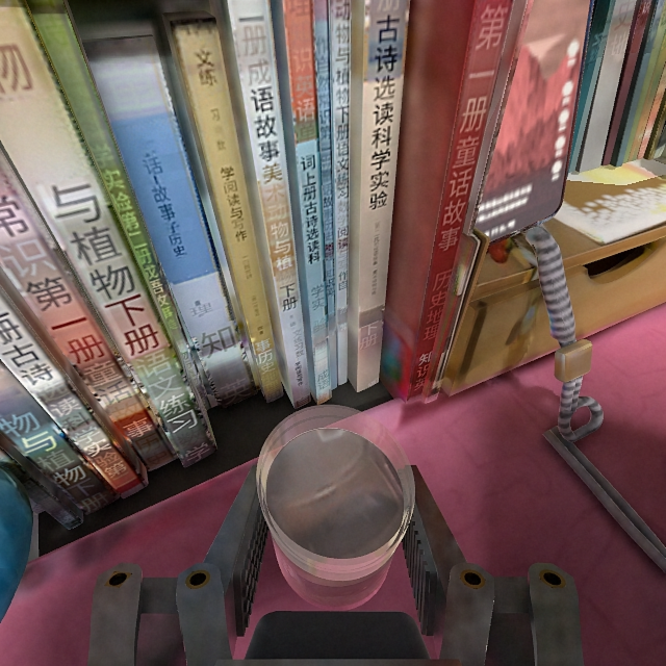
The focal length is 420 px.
Give me the depth of the smartphone located at column 539, row 128.
A) 119 mm
B) 382 mm
C) 213 mm

C)

Estimate the camera's range to the red storybook located at column 438, row 112.
A) 154 mm
B) 328 mm

A)

What is the direct line distance between the smartphone located at column 539, row 128 and the clear plastic jar located at column 317, row 477?
A) 344 mm
B) 69 mm
C) 118 mm
D) 201 mm

D)

Quick one: the spot at pixel column 326, row 260 nearer the lens than the clear plastic jar located at column 317, row 477?
A) Yes
B) No

B)

Camera-wise, the spot at pixel column 126, row 505 or the spot at pixel column 511, row 570, which is closer?
A) the spot at pixel column 511, row 570
B) the spot at pixel column 126, row 505

A)

How far is the spot at pixel column 126, row 505 from the red storybook located at column 438, row 112?
A) 143 mm
B) 250 mm

B)

From the camera's viewpoint, is the spot at pixel column 590, row 99 closer in than the spot at pixel column 239, row 552?
A) No
B) Yes

A)

